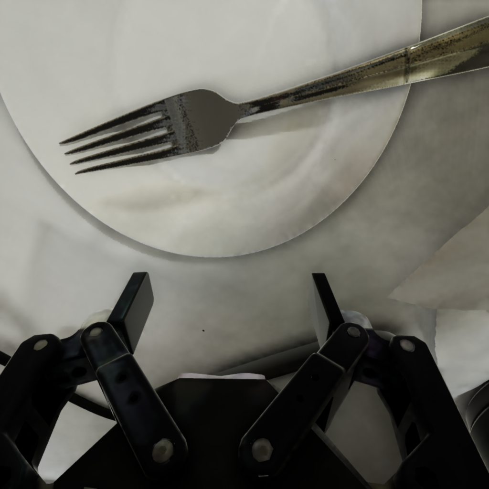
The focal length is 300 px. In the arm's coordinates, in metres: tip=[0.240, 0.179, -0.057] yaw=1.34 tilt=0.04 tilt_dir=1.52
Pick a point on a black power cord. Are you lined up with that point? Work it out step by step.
Black power cord: at (109, 413)
Going straight down, the gripper lands at: (230, 254)
Offset right in the picture: about -0.113 m
Offset up in the picture: about -0.163 m
Picture right, in the arm's axes = (cos(yaw), sin(yaw)) = (cos(1.34), sin(1.34)) = (0.229, 0.973)
Picture up, in the arm's axes = (-sin(yaw), cos(yaw)) = (-0.973, 0.229)
Move = offset right * picture right + offset up * picture up = -0.113 * (0.229, 0.973) + (-0.163) * (-0.973, 0.229) = (0.133, -0.147) m
New position = tip + move = (0.240, 0.179) + (0.133, -0.147) = (0.373, 0.032) m
Distance to move = sqrt(0.133^2 + (-0.147)^2) = 0.198 m
Lined up (within 0.02 m)? 0.198 >= 0.02, so no
